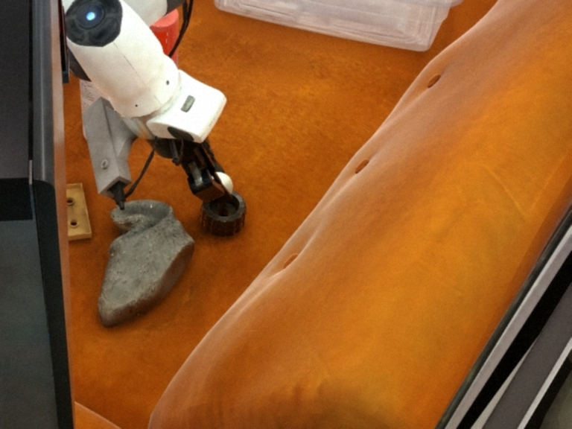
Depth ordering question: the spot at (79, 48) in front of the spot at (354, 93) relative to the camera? yes
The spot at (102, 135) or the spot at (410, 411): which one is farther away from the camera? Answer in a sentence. The farther one is the spot at (102, 135).
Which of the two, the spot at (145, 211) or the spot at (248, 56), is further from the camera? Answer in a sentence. The spot at (248, 56) is the farther one.
